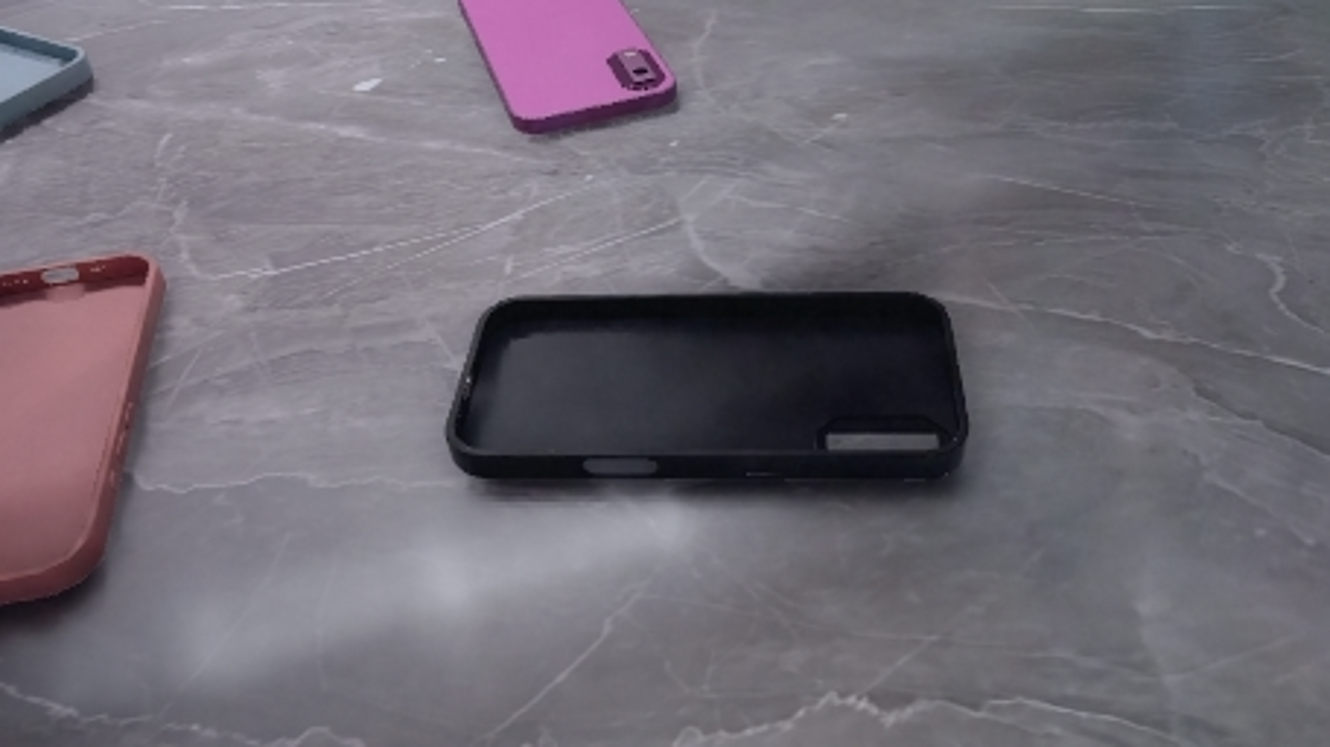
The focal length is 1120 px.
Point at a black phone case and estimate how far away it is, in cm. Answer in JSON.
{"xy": [899, 374], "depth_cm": 34.4}
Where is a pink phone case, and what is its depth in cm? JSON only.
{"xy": [18, 453], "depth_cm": 34.1}
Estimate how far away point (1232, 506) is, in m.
0.302
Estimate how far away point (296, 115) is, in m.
0.490
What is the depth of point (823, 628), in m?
0.281
